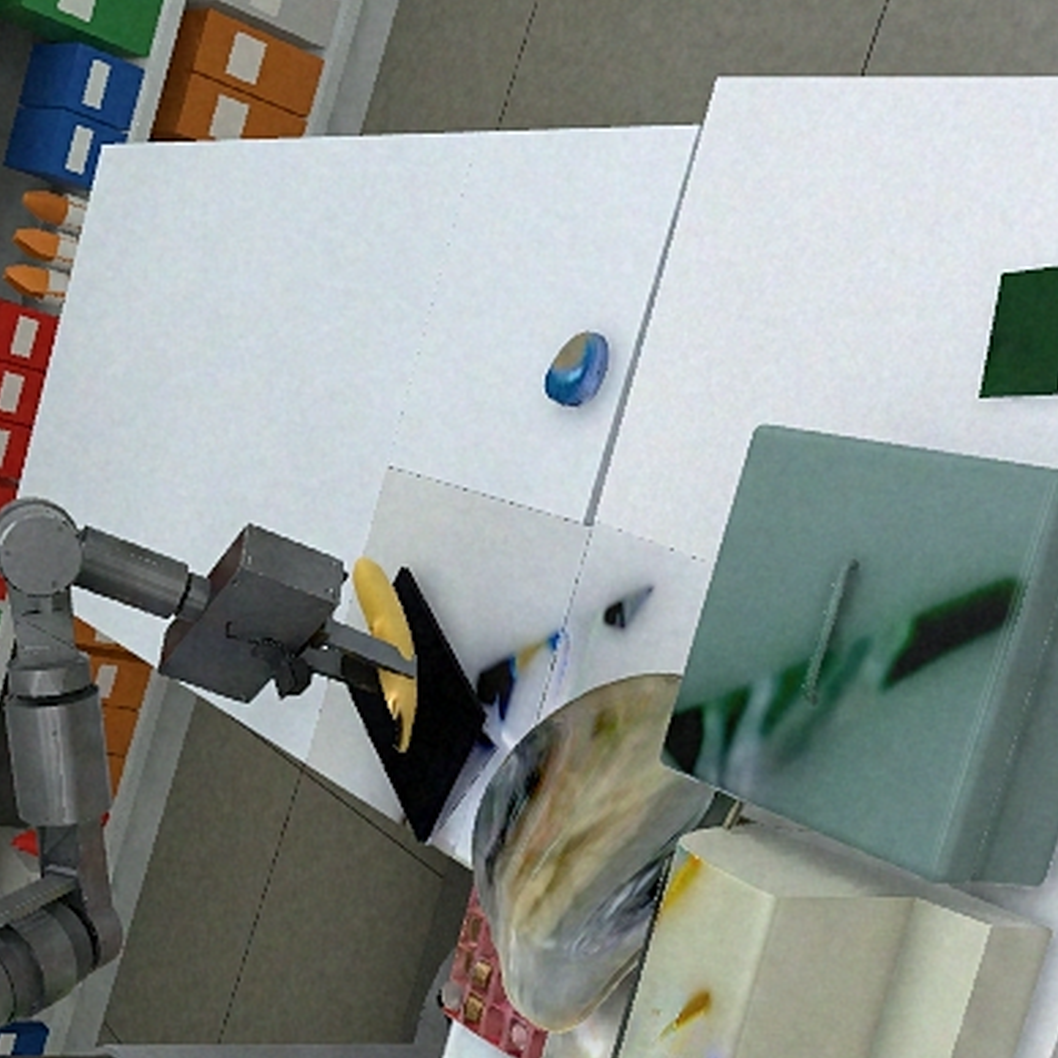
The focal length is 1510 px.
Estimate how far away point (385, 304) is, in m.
1.482
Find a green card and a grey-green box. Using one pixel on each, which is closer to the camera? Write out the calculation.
Green card: pixel (1029, 366), depth ≈ 90.4 cm
Grey-green box: pixel (969, 614), depth ≈ 79.2 cm
Depths: 79.2 < 90.4
Closer to the camera: grey-green box
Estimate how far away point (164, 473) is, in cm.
181.6
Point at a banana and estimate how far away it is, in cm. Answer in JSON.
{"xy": [369, 598], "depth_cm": 126.5}
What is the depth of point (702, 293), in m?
1.136
